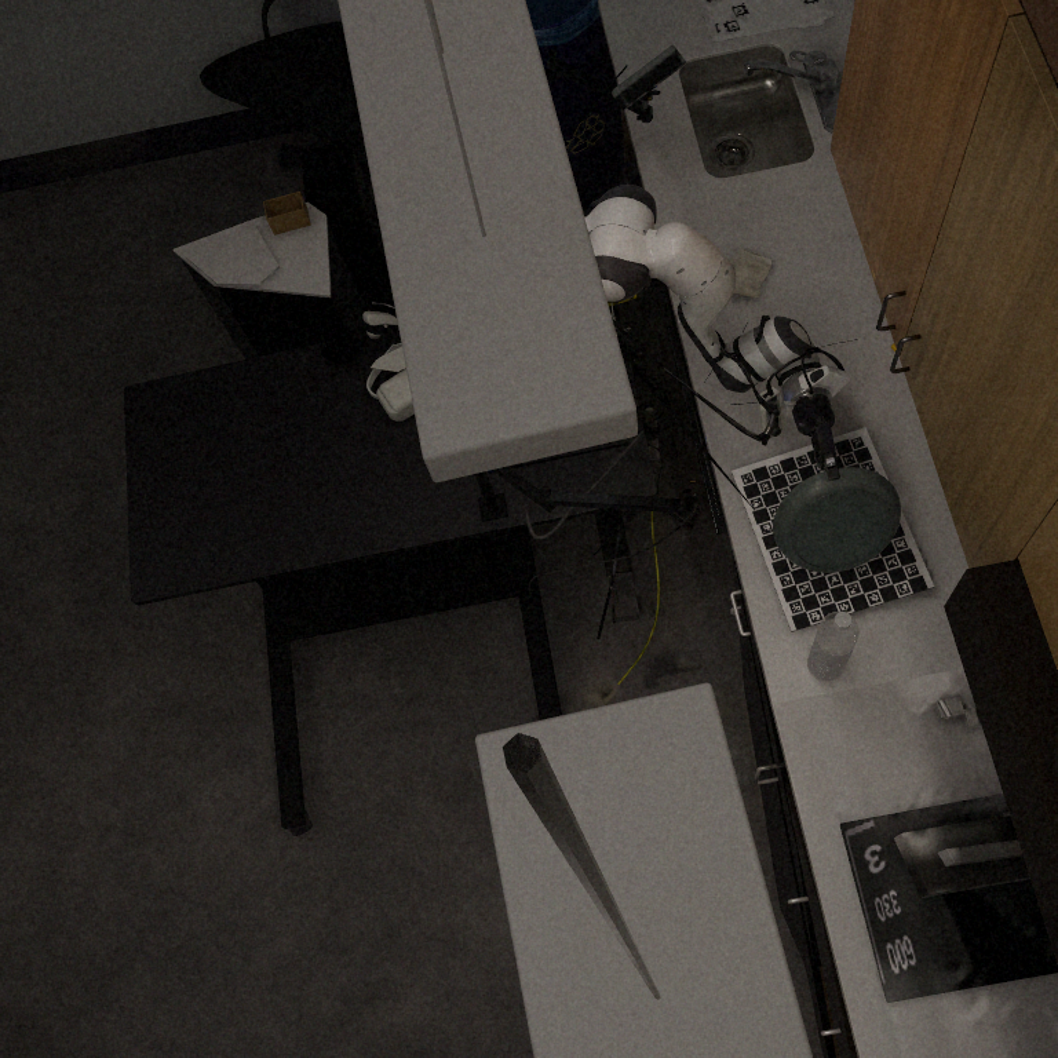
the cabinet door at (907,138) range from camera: 6 ft
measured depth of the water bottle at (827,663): 7 ft
